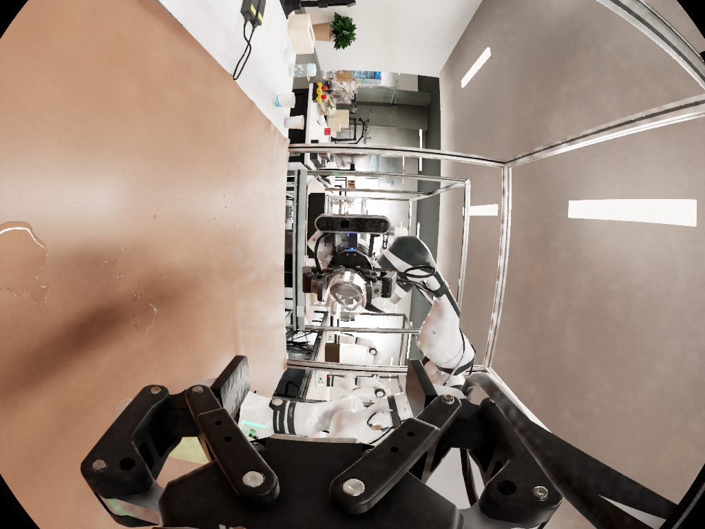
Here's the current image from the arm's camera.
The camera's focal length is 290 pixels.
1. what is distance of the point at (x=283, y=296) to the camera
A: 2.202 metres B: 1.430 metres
B
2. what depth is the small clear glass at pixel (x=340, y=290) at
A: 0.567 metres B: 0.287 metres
B
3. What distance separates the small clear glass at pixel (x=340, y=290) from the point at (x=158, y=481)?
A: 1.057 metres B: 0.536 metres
B
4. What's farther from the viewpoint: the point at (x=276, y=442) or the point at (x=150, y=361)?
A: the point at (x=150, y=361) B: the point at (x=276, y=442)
A
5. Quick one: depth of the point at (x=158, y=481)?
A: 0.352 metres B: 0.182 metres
A
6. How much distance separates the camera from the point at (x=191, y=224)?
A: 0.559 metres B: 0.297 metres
A
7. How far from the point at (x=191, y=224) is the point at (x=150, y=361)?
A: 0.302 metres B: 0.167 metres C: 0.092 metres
A
